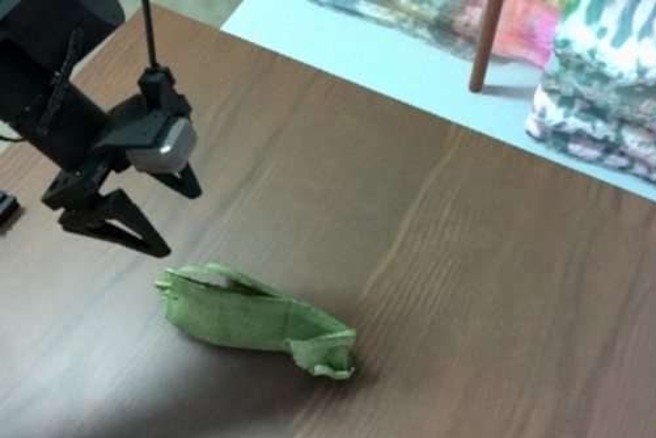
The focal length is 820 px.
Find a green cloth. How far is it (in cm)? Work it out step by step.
Location: (291, 323)
Edges: (154, 283), (350, 349)
Size in pixels = √((350 - 154)² + (349 - 283)²) = 207 px
Real size ≈ 20.2 cm
Depth = focal length · real size / size in pixels = 820 · 20.2 / 207 = 80.0 cm
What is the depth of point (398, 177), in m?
0.985
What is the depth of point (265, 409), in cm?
81.4
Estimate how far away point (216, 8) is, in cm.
214.8
